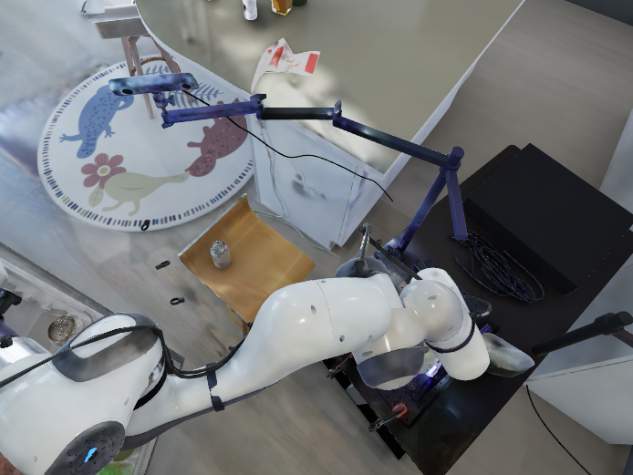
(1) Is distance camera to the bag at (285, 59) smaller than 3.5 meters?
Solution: yes
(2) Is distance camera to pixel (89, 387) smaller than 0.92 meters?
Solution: yes
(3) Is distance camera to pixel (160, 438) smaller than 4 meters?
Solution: yes
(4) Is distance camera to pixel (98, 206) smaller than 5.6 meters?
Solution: yes
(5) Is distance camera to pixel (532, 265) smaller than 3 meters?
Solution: yes
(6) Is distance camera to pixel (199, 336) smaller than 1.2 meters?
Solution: no
